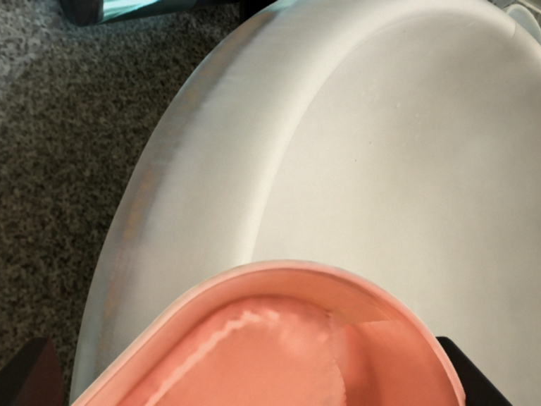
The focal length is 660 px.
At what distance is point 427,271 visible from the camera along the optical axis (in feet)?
1.373

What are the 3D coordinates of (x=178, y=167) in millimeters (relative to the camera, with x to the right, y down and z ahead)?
(-27, -10, 190)

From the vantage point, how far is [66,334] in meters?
0.292

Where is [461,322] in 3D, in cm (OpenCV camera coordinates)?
(12.3, 7.7, 43.1)

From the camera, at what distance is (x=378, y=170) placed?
0.381m

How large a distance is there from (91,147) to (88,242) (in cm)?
4.6

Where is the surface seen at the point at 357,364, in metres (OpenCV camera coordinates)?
(0.017, 0.031, 0.128)

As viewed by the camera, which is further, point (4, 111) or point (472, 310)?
point (472, 310)

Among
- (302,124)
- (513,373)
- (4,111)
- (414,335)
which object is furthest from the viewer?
(513,373)

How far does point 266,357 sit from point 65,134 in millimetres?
210

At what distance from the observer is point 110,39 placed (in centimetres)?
33.1

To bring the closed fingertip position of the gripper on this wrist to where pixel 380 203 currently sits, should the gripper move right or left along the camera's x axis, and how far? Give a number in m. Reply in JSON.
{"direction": "right", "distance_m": 0.069}

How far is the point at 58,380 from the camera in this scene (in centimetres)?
10.8

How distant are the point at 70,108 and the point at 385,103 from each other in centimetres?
16.0

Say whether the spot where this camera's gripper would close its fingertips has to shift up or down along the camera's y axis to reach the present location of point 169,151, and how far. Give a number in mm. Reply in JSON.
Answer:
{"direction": "up", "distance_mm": 41}

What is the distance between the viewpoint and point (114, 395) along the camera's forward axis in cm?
11.0

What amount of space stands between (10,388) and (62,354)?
0.212 metres

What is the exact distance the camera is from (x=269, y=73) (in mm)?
204

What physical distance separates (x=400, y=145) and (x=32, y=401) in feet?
1.021

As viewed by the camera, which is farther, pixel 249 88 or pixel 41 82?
pixel 41 82

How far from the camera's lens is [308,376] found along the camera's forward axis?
0.128 metres

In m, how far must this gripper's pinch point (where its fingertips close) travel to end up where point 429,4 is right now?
0.199

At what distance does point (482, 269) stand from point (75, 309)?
262 mm

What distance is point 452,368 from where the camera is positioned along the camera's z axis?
0.090 metres

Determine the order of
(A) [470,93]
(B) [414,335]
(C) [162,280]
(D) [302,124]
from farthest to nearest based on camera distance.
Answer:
(A) [470,93] → (D) [302,124] → (C) [162,280] → (B) [414,335]

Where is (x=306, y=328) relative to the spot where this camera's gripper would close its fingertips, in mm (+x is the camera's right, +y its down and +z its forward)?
(12, -2, 20)
